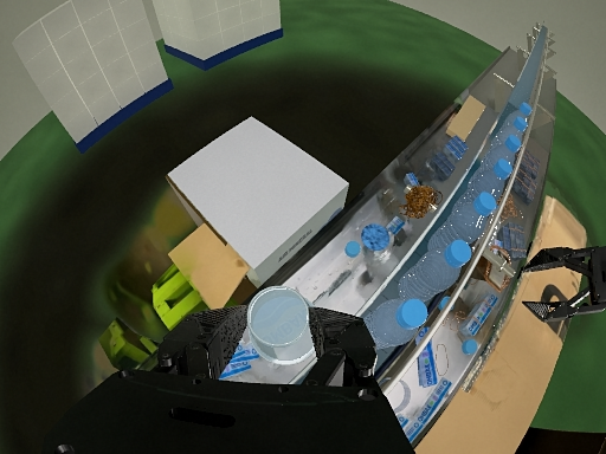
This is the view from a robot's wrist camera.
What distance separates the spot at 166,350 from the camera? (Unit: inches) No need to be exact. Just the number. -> 4
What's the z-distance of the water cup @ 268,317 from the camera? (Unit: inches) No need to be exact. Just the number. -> 7
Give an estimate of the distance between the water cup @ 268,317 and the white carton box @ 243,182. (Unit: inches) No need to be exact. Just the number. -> 16
